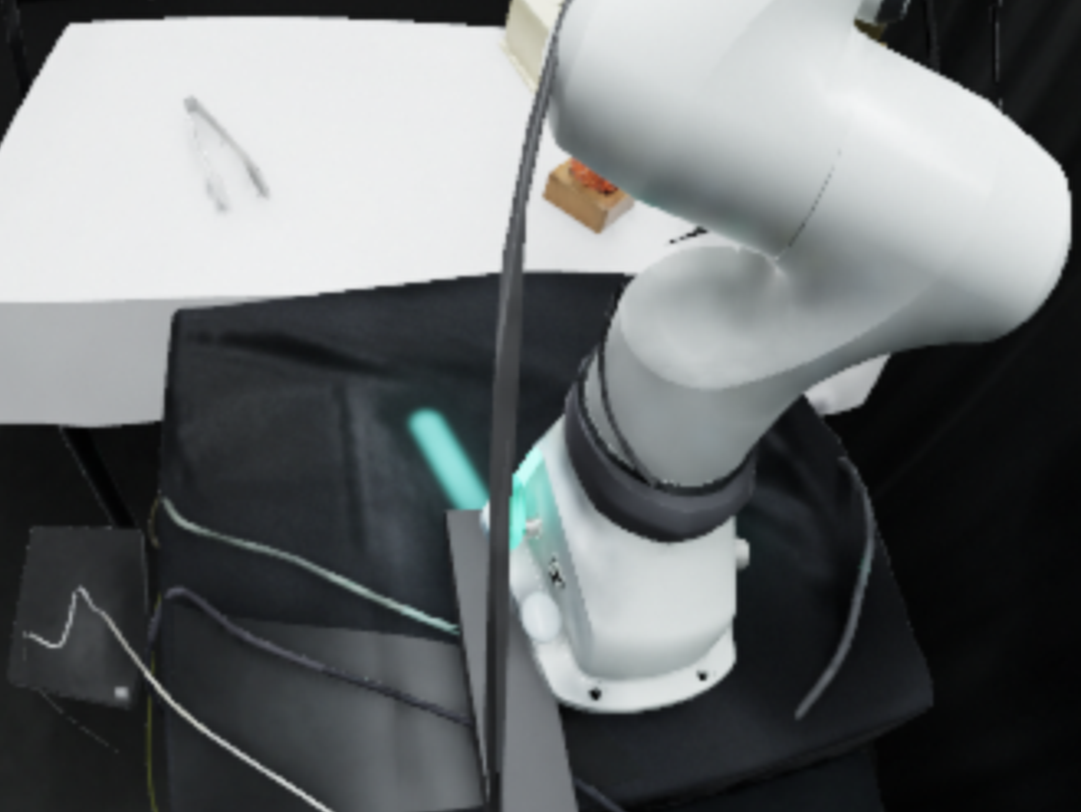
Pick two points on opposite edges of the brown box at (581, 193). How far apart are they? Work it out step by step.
True span ≈ 10.1 cm
Endpoints: (548, 172), (620, 219)
Span in pixels = √((620 - 548)² + (219 - 172)²) = 86 px
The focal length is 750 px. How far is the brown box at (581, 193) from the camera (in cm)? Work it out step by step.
Distance = focal length × true span / span in pixels = 750 × 10.1 / 86 = 88.1 cm
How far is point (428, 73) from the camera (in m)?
1.034
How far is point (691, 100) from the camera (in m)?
0.258
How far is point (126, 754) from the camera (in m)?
0.988
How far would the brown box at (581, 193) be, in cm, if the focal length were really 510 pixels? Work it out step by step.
Distance = focal length × true span / span in pixels = 510 × 10.1 / 86 = 59.9 cm
